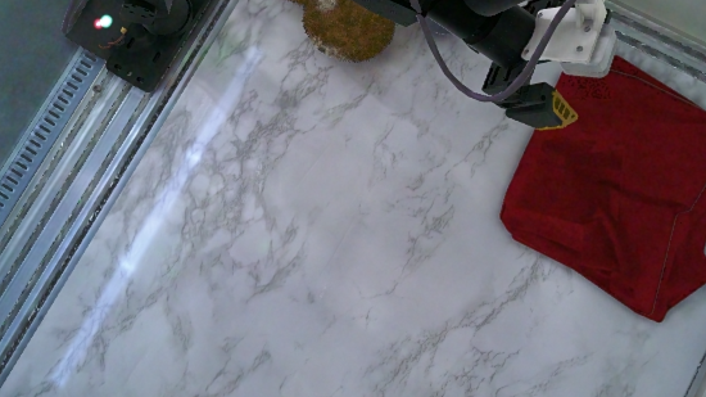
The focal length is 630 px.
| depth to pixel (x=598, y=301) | 0.729 m |
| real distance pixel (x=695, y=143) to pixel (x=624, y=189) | 0.102 m |
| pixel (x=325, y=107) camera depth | 0.787 m |
